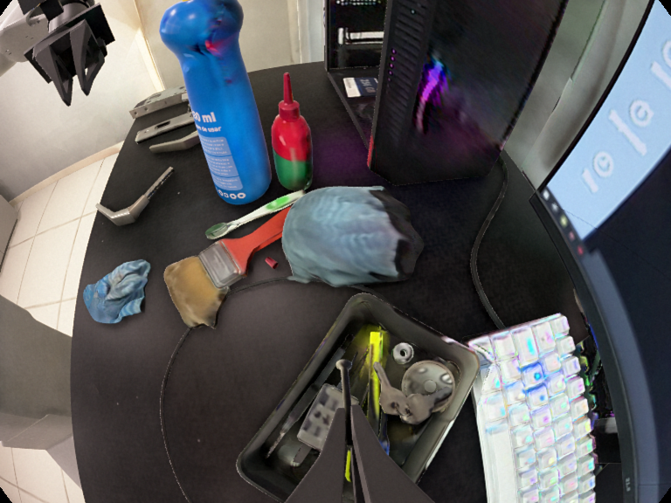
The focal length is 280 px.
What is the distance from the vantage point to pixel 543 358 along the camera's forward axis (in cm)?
17.6

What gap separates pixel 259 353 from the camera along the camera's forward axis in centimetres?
21.8

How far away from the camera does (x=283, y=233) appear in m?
0.24

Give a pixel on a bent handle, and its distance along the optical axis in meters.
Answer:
(184,142), 0.336 meters

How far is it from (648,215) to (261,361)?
0.29 metres

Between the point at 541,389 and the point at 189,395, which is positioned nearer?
the point at 541,389

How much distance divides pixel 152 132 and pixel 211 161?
0.25 metres

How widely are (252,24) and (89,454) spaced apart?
5.032ft

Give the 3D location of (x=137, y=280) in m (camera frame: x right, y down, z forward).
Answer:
(-0.204, 0.030, 0.241)

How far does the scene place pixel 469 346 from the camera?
0.658ft

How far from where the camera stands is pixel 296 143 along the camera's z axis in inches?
9.73

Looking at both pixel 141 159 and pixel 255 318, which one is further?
pixel 141 159

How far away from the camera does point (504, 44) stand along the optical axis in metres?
0.16

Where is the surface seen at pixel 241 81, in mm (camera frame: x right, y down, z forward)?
(-75, -136, 189)

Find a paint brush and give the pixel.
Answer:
[208,291]

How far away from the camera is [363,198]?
0.855 ft

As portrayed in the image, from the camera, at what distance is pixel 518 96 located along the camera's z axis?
0.21m

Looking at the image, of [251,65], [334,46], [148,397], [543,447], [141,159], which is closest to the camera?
[543,447]

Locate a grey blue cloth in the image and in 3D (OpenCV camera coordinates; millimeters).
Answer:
(349, 253), at (12, 2, 233)

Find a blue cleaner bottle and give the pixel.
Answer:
(214, 72)

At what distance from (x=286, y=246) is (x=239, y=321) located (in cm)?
7.8
